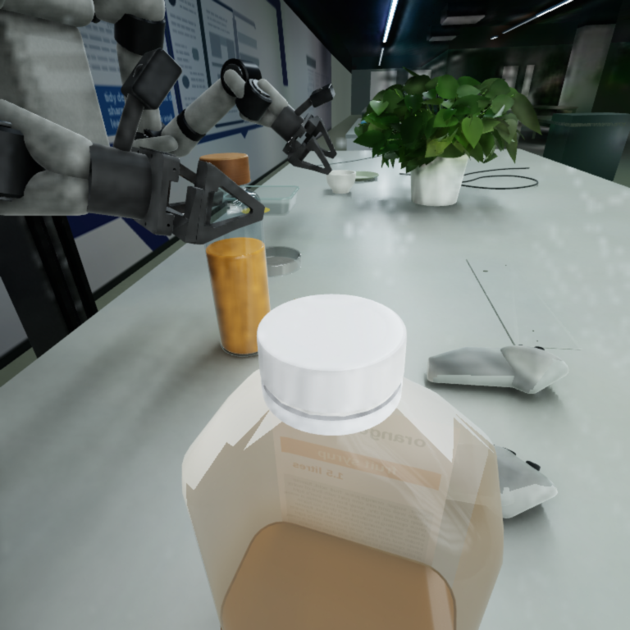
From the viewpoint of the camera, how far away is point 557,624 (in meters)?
0.23

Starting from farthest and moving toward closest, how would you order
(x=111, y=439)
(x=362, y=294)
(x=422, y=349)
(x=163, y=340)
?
1. (x=362, y=294)
2. (x=163, y=340)
3. (x=422, y=349)
4. (x=111, y=439)

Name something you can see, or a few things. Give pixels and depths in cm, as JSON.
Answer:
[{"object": "handheld controller", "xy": [537, 365], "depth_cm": 37.4}, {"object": "small white bowl", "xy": [336, 184], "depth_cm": 123.8}, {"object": "green plant", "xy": [441, 140], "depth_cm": 92.6}]

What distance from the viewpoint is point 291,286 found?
25.49 inches

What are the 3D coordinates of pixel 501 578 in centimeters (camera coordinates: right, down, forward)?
(11.9, 16.9, 25.0)

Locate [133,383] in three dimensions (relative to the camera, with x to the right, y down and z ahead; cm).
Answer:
(-20.2, 7.6, 43.3)

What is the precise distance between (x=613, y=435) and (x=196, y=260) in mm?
684

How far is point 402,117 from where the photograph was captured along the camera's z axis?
976 mm

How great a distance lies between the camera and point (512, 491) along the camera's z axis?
26.3 centimetres

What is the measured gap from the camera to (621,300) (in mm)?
576

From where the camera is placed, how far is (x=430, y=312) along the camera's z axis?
21.95 inches

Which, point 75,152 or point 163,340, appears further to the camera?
point 163,340

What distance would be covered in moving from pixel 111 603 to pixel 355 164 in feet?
6.01

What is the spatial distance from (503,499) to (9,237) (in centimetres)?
87.9

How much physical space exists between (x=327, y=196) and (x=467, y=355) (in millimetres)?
938

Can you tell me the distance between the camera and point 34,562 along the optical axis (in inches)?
10.47

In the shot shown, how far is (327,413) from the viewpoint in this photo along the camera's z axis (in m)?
0.10

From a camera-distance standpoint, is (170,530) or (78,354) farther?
(78,354)
